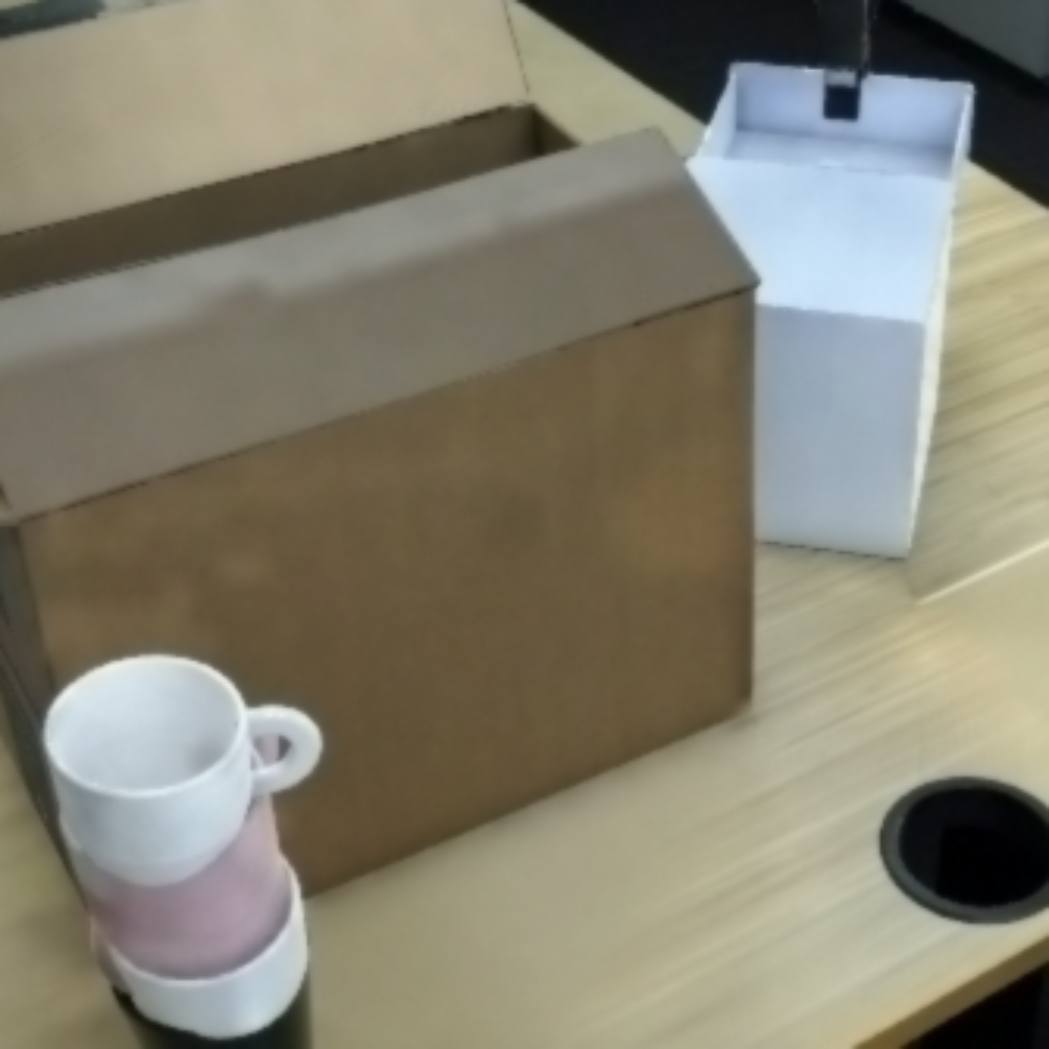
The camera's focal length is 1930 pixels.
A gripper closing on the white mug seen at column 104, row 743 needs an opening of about 3 in.
